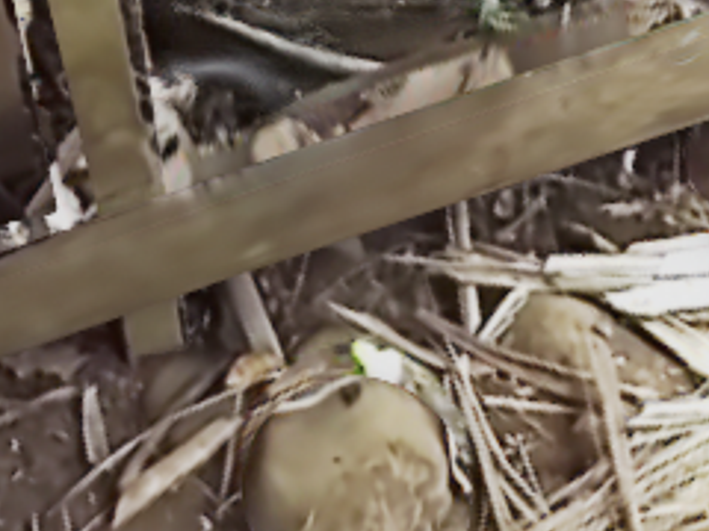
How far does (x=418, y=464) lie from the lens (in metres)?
1.009

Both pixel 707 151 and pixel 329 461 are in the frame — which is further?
pixel 707 151

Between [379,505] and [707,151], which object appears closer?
[379,505]

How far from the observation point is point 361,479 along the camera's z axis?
991 millimetres

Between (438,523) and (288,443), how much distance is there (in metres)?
0.121

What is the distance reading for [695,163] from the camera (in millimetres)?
1182

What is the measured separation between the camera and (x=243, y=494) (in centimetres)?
102.2

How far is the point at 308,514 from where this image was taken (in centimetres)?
97.6

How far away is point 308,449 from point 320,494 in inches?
1.52

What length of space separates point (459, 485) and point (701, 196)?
0.338 metres

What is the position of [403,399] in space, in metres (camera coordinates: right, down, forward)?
(0.036, 0.100, 1.059)

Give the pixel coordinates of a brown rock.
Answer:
[332, 494]

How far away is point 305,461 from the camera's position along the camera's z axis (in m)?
1.002

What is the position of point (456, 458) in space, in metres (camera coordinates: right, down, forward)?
(0.073, 0.140, 1.037)

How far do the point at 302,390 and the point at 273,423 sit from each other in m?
0.039

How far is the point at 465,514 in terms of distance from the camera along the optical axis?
1.012m

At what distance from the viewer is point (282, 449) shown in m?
1.016
